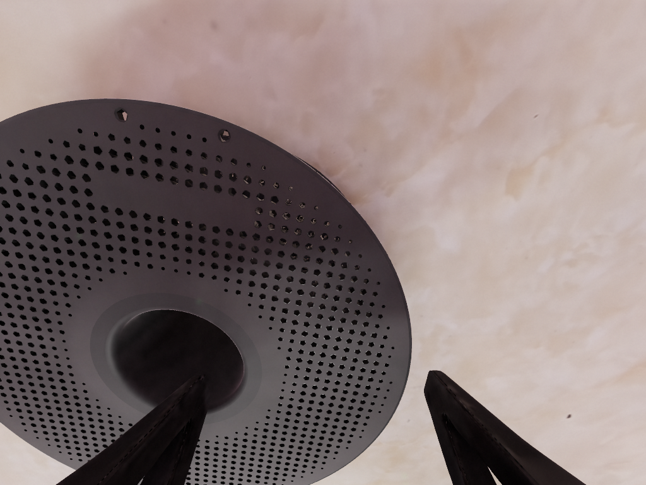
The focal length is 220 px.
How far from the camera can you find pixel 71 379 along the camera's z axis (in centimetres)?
9.5

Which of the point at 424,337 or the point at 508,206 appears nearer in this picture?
the point at 508,206

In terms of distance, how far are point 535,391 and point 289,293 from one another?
0.814 ft

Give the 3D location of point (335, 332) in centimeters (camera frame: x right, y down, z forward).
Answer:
(0.5, 3.6, 8.6)

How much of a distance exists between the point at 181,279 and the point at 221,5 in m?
0.134

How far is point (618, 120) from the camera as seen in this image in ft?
0.399

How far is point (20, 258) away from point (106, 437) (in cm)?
9.5

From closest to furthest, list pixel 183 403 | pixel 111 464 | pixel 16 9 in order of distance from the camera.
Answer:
pixel 111 464
pixel 183 403
pixel 16 9

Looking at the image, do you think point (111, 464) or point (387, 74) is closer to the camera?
point (111, 464)

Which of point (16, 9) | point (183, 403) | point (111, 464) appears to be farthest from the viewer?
point (16, 9)

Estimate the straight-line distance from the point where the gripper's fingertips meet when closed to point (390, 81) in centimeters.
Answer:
15.4

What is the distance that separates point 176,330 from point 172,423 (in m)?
0.073

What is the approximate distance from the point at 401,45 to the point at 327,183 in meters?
0.101

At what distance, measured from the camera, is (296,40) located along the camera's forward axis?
112mm

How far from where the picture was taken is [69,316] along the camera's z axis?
85 mm

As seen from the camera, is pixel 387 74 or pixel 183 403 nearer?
pixel 183 403

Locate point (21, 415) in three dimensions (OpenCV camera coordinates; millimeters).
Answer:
(-142, 82, 102)

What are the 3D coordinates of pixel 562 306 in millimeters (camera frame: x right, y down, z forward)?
(177, 47, 160)

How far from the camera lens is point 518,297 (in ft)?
0.518

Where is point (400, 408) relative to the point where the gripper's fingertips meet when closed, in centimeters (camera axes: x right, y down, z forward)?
(7.2, 9.0, 10.5)

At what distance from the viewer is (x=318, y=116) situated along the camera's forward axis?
4.81 inches

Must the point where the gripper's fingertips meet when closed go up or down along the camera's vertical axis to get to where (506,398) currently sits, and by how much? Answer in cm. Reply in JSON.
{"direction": "down", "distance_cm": 7.8}

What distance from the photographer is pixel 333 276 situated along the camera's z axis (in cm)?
7.9

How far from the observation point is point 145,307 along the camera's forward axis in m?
0.083

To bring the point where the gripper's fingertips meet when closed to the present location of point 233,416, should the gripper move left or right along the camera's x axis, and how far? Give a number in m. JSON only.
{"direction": "left", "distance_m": 0.040}

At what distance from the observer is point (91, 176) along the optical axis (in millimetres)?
69

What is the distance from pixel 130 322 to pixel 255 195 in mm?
82
